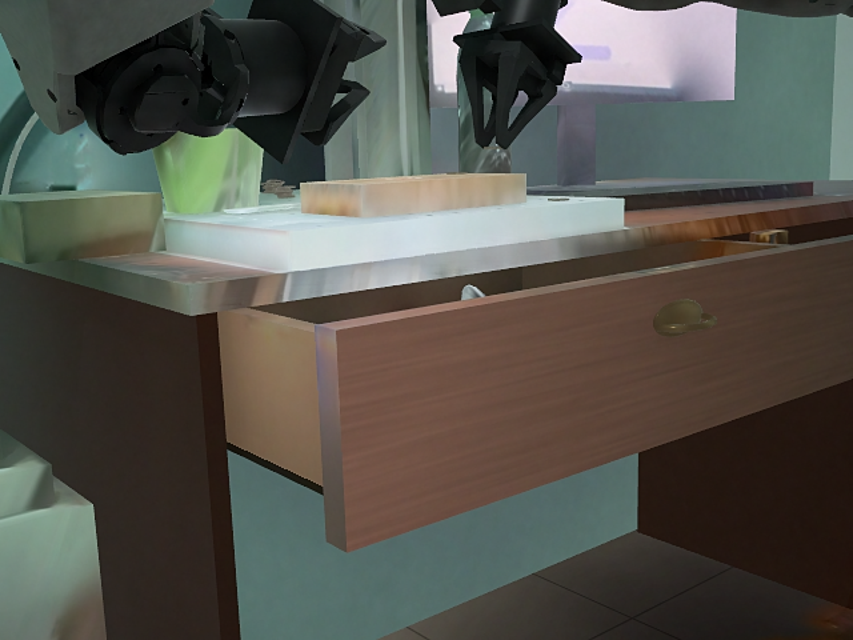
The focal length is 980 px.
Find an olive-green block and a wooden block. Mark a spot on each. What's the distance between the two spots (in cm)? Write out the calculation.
Olive-green block: at (59, 228), depth ≈ 78.7 cm
Wooden block: at (419, 198), depth ≈ 79.4 cm
Difference across the image ≈ 29.1 cm
Depth difference = 79.4 - 78.7 = 0.7 cm
Straight-line distance = √(difference across the image² + depth difference²) = √(29.1² + 0.7²) = 29.1 cm
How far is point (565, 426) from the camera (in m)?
0.67
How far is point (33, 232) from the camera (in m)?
0.78
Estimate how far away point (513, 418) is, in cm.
63.5
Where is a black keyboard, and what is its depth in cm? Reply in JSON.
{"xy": [763, 191], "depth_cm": 120.2}
